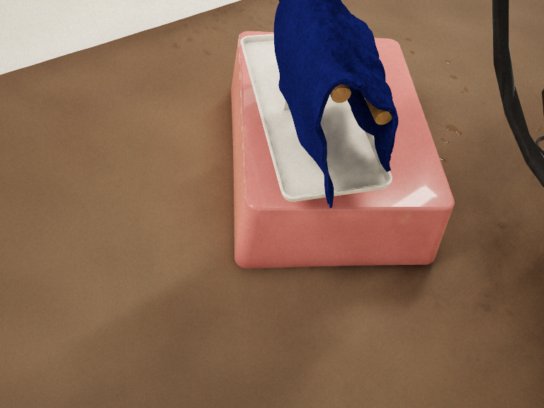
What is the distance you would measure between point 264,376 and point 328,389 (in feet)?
0.212

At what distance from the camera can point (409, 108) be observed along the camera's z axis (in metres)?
0.641

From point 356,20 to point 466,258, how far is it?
330 millimetres

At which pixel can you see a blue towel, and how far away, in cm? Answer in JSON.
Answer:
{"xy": [307, 81], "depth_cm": 41.2}

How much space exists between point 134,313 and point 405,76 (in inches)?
17.47

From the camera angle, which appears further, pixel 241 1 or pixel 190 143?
pixel 241 1

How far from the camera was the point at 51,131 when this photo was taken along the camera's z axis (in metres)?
0.702

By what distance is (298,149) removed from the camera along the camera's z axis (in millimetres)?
520

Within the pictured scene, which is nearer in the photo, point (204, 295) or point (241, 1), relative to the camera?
point (204, 295)

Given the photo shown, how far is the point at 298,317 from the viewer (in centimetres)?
56.3

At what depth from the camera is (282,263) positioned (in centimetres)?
59.5

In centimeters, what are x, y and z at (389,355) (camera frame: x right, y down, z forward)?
(12.3, 15.9, 54.4)

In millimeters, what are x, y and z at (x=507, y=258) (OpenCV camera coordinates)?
(292, 67, 635)

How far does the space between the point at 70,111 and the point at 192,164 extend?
190 millimetres

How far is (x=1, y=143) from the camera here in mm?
682

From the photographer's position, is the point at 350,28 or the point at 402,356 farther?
the point at 402,356

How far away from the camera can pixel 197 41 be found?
853 mm

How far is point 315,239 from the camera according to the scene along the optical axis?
56.7cm
